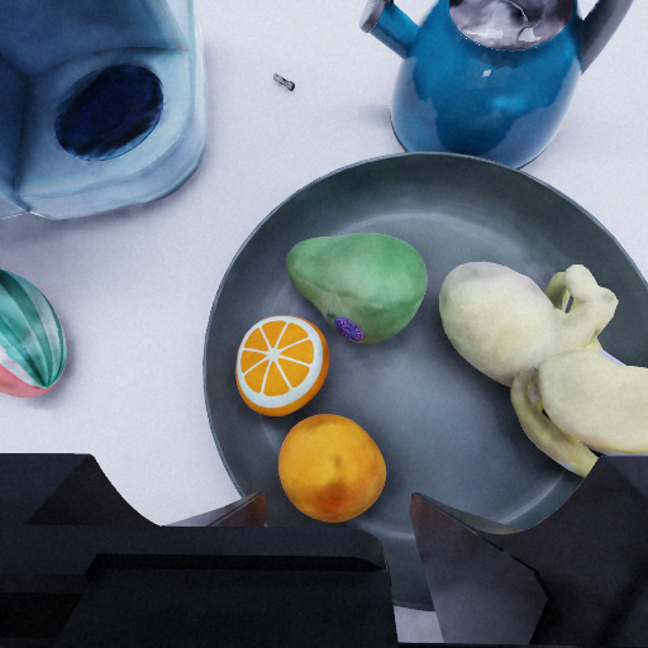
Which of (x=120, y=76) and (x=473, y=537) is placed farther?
(x=120, y=76)

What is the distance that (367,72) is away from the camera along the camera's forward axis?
288 mm

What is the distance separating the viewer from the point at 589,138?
252 mm

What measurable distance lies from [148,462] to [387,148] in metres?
0.281

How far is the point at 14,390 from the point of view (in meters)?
0.221

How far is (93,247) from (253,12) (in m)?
0.255

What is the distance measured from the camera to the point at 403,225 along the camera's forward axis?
24.6cm

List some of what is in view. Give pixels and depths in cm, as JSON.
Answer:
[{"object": "orange toy food", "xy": [328, 466], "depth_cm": 16.9}, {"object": "green toy food", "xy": [375, 309], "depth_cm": 18.0}, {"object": "blue kettle", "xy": [492, 98], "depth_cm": 20.4}]

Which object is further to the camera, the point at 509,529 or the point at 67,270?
the point at 67,270

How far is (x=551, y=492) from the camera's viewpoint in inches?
7.68

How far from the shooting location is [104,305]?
26.4cm

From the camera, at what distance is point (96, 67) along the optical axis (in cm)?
26.3

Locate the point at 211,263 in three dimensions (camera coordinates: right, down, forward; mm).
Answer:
(-83, -45, 262)

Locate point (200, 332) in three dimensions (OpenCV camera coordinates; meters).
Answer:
(-0.088, 0.006, 0.250)

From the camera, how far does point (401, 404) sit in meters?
0.217

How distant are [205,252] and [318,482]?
0.183 metres

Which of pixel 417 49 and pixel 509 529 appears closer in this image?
pixel 509 529

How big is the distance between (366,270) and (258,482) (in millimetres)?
132
